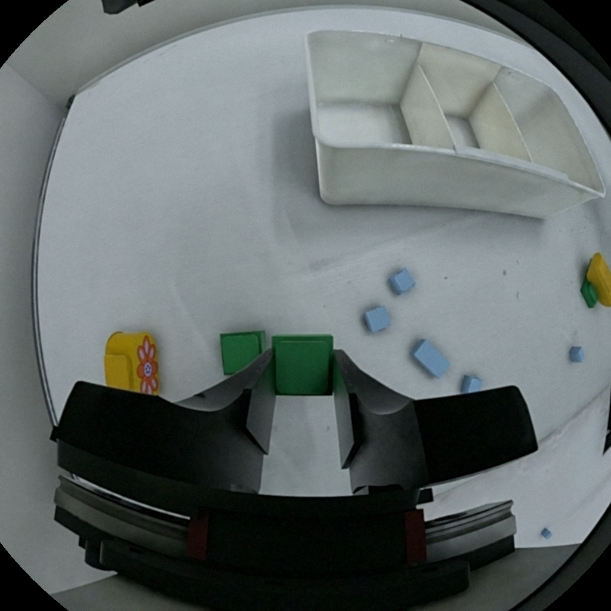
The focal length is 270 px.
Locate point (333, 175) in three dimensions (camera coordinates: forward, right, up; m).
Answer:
(0.164, 0.019, 0.087)

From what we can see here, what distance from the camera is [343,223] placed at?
0.707 feet

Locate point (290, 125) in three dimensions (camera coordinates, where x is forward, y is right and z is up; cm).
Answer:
(22.5, -1.5, 18.0)

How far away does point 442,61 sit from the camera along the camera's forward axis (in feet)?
0.49

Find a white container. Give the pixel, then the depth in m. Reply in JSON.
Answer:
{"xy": [502, 132], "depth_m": 0.171}

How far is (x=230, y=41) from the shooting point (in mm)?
244

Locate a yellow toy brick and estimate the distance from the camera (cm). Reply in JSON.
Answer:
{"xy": [602, 286], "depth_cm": 17.6}

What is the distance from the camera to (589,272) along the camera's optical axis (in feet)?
0.61

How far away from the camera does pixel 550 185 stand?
5.33 inches

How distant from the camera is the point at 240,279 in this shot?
214 mm

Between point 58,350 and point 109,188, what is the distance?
199 mm

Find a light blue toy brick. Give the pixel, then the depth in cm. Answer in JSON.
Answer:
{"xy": [400, 283], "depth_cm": 19.9}

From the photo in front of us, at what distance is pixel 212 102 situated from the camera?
0.23m

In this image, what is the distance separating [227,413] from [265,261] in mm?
161

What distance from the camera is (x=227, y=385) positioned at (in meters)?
0.09

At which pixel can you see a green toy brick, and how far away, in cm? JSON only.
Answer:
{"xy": [301, 360], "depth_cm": 13.1}

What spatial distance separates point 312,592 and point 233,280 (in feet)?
0.70

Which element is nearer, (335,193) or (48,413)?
(335,193)

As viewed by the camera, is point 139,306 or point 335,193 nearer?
point 335,193

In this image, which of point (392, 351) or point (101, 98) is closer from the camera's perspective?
point (392, 351)

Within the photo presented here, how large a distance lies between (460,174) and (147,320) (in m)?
0.28
